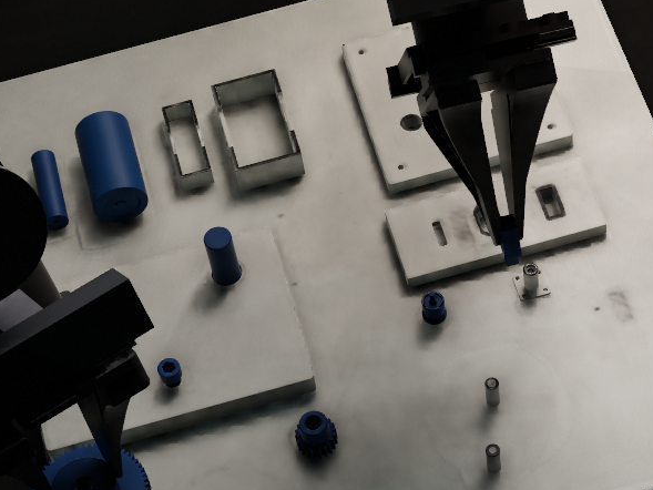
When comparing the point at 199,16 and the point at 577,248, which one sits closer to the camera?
the point at 577,248

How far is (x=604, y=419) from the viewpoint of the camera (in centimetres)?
115.6

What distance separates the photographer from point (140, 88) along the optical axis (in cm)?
131.8

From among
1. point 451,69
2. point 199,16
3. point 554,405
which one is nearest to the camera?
point 451,69

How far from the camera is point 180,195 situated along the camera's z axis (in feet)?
4.16

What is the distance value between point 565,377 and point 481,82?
0.615 feet

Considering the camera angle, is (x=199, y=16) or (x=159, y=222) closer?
(x=159, y=222)

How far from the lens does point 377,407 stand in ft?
3.86

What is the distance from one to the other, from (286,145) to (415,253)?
11.5cm

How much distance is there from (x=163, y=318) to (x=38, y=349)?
289mm

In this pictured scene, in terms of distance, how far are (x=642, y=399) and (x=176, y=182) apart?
0.31 meters

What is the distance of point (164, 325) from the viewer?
3.948 ft

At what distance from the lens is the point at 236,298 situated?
3.964 feet

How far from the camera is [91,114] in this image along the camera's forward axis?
1.27 meters

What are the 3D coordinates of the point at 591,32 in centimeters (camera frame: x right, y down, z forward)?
(15.9, -12.8, 130.4)

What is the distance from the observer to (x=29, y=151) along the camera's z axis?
4.264ft

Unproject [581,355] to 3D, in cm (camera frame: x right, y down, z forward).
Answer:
(13.9, 6.0, 118.0)
